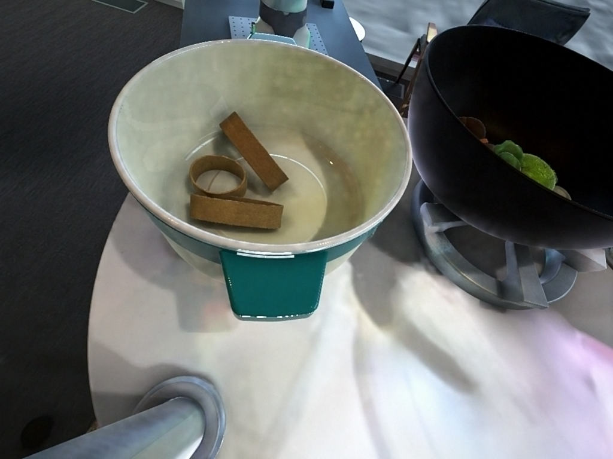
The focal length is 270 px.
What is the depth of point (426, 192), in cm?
21.1
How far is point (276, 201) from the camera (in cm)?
16.2
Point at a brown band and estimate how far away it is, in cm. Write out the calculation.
Position in the image: (240, 141)
Opposite edges: (226, 117), (280, 185)
Apparent span = √((280 − 226)² + (185 − 117)²) = 87 px
Actual span ≈ 5.2 cm
Distance = focal length × actual span / apparent span = 270 × 5.2 / 87 = 16.1 cm
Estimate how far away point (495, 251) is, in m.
0.209
